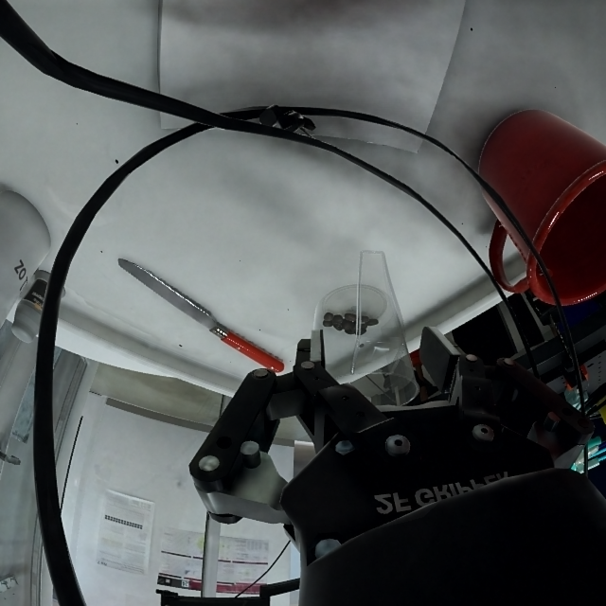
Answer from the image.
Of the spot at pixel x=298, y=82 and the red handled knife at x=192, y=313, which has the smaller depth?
spot at pixel x=298, y=82
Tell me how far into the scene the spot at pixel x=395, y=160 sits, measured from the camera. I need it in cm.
15.1
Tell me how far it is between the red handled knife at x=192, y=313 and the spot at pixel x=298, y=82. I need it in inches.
8.3
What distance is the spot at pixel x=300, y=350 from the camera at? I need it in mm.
143
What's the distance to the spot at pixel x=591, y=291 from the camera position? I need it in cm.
11.2
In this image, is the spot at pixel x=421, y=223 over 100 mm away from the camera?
Yep.
